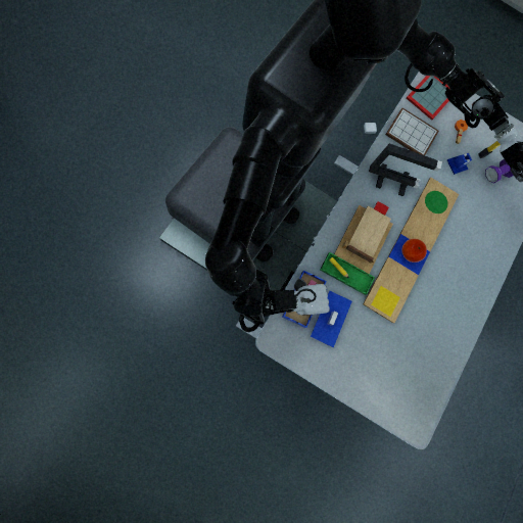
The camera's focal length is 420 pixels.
[request] width of the orange?
[reply] Approximately 0.07 m.
[request] what is distance between the board located at x=424, y=136 and the long board located at x=382, y=299
[reply] Approximately 0.59 m.
